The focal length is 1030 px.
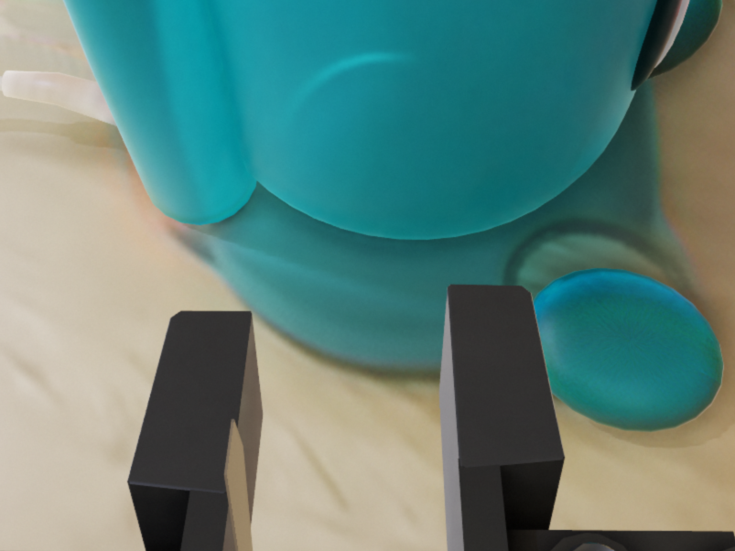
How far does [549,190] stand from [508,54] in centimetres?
5.9

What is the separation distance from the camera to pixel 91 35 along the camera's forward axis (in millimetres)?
174

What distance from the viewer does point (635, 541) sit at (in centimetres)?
7.6

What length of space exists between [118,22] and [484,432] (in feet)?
0.378

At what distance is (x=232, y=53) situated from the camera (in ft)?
0.609

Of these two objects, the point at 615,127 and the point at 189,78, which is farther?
the point at 615,127

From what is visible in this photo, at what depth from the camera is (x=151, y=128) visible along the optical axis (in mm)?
199

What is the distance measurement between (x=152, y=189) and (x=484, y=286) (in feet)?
0.510

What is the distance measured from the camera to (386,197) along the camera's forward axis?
0.213 meters

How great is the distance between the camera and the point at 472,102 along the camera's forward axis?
0.184 m

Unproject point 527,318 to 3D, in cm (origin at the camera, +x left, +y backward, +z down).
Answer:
(-1.4, -8.8, 0.4)

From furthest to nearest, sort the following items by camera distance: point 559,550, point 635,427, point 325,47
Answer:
point 635,427 > point 325,47 > point 559,550

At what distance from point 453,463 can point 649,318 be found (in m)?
0.154

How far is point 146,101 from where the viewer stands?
0.189 metres

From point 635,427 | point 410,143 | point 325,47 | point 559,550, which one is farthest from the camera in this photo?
point 635,427

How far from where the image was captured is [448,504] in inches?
3.42

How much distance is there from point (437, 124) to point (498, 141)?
15 millimetres

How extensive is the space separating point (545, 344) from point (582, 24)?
7.8 cm

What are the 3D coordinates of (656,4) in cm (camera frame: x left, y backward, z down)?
(-5.5, -19.4, -5.1)

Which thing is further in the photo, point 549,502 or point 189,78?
point 189,78

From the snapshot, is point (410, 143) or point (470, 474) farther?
point (410, 143)

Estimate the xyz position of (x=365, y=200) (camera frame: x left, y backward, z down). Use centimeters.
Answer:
(0.0, -21.6, -1.6)

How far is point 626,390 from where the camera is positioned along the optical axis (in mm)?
223
